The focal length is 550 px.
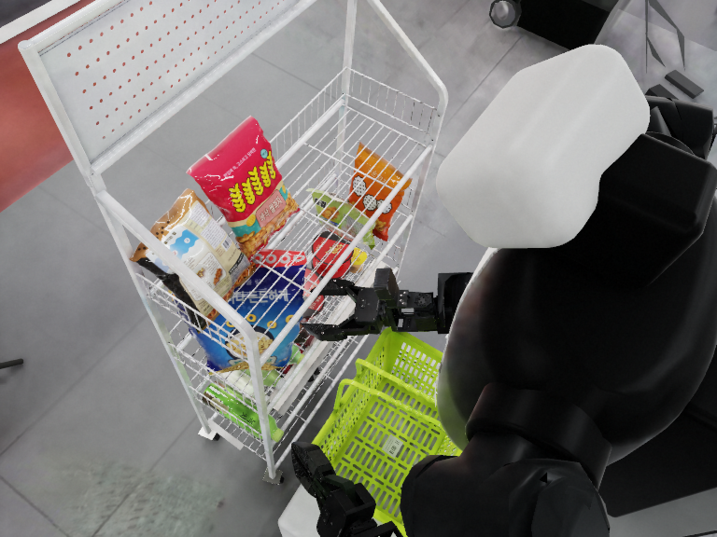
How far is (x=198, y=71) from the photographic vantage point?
2.675ft

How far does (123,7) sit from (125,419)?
1462 millimetres

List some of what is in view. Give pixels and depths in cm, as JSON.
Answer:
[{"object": "red snack bag", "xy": [257, 204], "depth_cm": 102.1}, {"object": "green basket", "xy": [386, 342], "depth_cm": 117.3}, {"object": "white wire rack", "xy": [90, 156], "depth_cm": 71.1}]

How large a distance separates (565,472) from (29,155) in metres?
2.541

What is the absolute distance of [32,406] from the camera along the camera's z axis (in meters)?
1.761

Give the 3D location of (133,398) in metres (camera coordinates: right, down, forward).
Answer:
(-0.746, 0.431, 1.809)

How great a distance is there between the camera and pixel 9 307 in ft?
6.342

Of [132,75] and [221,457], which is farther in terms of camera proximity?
[221,457]

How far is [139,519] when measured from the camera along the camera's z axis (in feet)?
5.323

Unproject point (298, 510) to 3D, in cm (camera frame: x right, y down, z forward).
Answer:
(-12.4, 50.0, 112.6)

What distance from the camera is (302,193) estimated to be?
7.686 ft

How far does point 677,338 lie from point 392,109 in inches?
95.28

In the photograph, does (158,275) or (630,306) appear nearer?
(630,306)

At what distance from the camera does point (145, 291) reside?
978 mm

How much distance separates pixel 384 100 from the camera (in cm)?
271.0

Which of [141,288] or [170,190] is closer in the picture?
[141,288]

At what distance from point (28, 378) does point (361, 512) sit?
4.980ft

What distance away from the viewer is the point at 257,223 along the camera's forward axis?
3.389 feet
